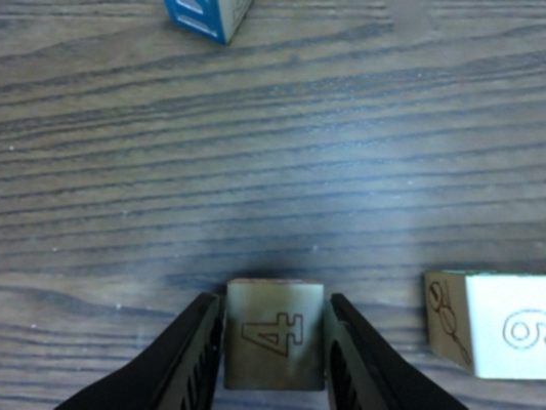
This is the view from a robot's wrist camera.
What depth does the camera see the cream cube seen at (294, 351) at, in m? Estimated at 0.089 m.
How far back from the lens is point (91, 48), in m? It's about 0.142 m away.
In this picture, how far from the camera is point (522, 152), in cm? About 13.6 cm from the camera.
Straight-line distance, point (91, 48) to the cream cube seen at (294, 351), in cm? It comes to 15.7 cm.
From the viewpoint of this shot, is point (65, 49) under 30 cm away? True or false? true
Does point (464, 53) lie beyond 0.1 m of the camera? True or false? true
